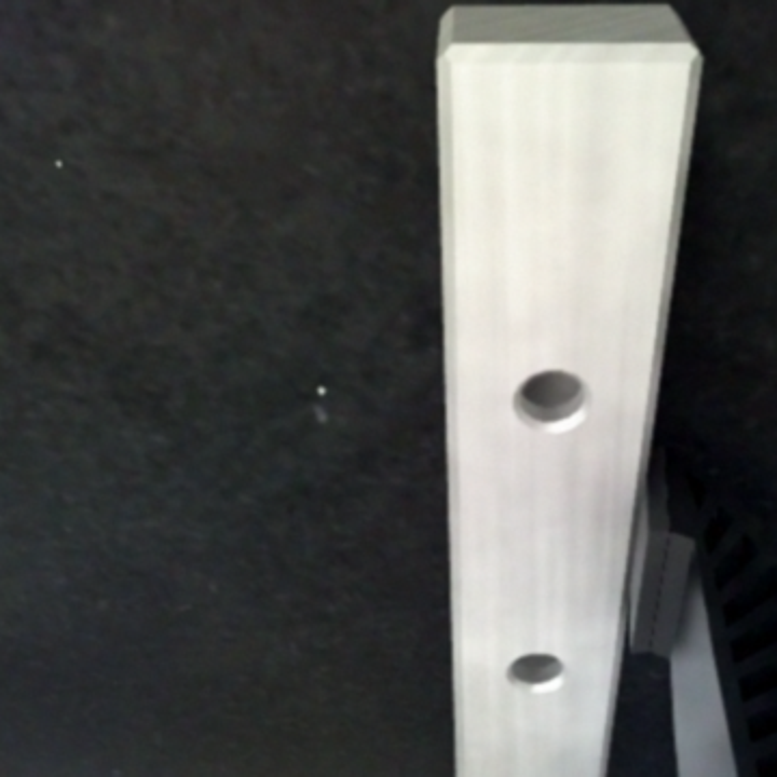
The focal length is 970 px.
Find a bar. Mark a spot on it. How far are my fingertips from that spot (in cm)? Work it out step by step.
Where the fingertips would meet: at (607, 506), depth ~ 10.0 cm
Bar: at (529, 499), depth ~ 8.9 cm
Forward = object depth - fingertip depth = 8.9 - 10.0 = -1.1 cm
Right of the fingertips ~ -0.9 cm
Down from the fingertips ~ -0.2 cm
Distance = sqrt(forward**2 + right**2 + down**2) = sqrt((-1.1)**2 + (-0.9)**2 + (-0.2)**2) = 1.4 cm
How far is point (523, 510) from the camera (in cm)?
9.0
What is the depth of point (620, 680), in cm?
16.4
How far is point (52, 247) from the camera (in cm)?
11.5
